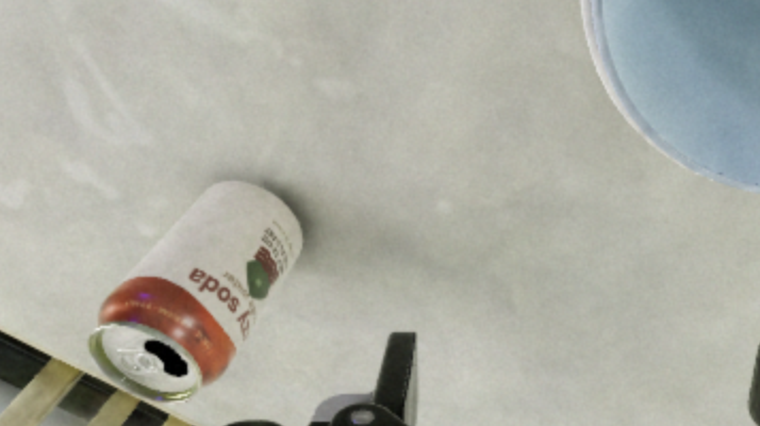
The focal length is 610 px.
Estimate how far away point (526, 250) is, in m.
0.352
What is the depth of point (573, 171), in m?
0.315
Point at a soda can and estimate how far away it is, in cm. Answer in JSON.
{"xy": [186, 350], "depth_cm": 27.4}
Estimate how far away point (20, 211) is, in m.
0.413
